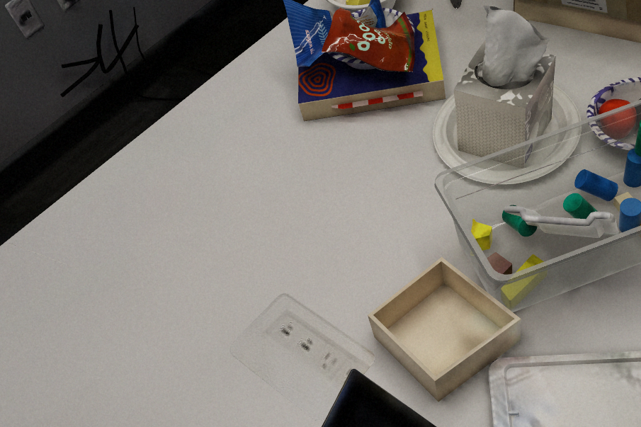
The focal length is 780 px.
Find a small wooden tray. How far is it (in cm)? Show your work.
Location: (454, 318)
Opposite edges: (410, 281), (480, 370)
Size in pixels = √((480 − 410)² + (370 − 281)²) = 113 px
Physical size ≈ 14.4 cm
Distance from the camera = focal length × physical size / size in pixels = 780 × 14.4 / 113 = 99.4 cm
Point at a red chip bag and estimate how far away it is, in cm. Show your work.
Location: (389, 52)
Opposite edges: (326, 37), (414, 42)
Size in pixels = √((414 − 326)² + (42 − 37)²) = 88 px
Physical size ≈ 14.1 cm
Distance from the camera = focal length × physical size / size in pixels = 780 × 14.1 / 88 = 125.0 cm
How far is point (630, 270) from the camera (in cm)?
104.3
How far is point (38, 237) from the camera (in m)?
1.262
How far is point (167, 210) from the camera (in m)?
1.249
